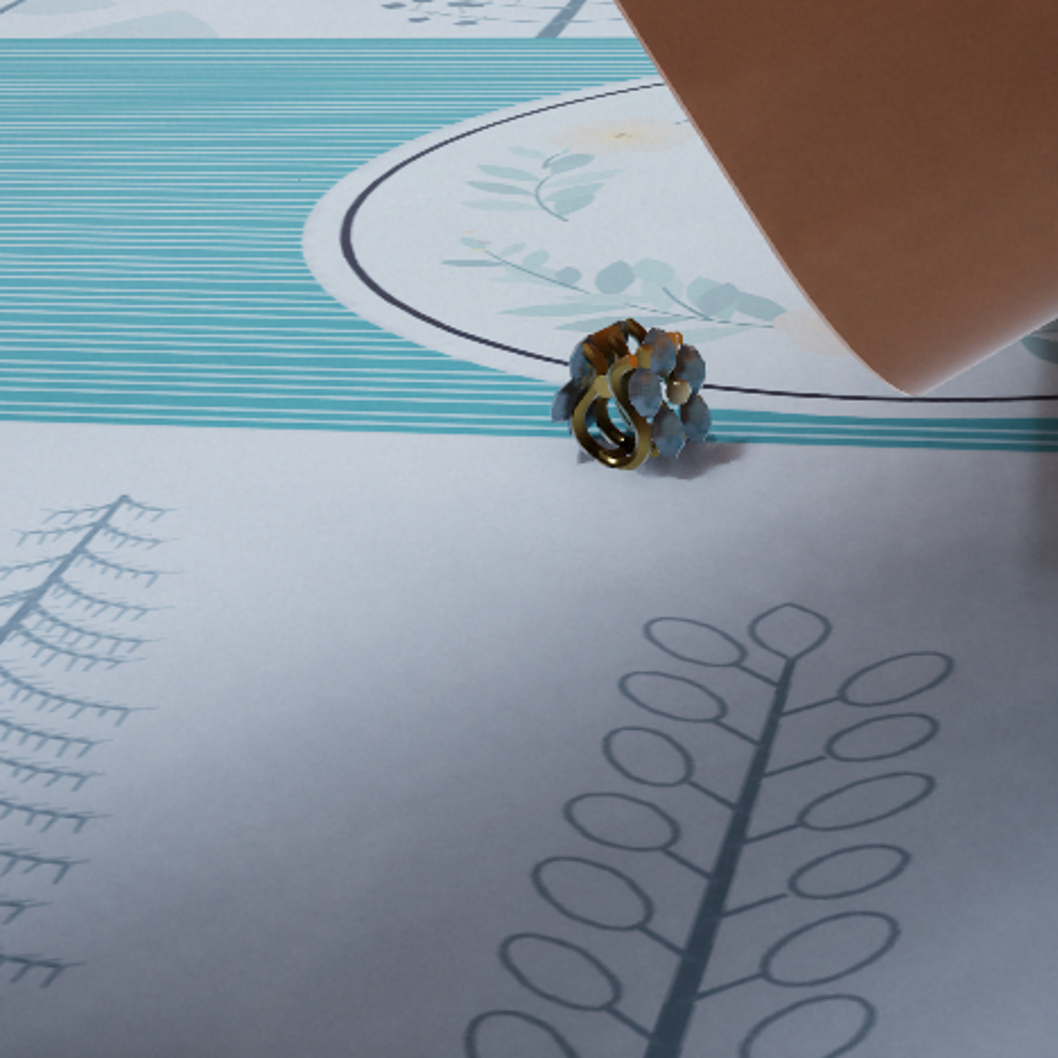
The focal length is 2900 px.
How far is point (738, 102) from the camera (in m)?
0.291
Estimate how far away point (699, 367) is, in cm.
36.0
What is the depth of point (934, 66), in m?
0.286
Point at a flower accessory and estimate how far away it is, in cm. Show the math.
Location: (627, 378)
Edge pixels: (551, 403), (702, 385)
Span in the image = √((702 − 551)² + (403 − 385)²) = 152 px
Real span ≈ 1.9 cm
Distance = focal length × real span / span in the image = 2900 × 1.9 / 152 = 36.2 cm
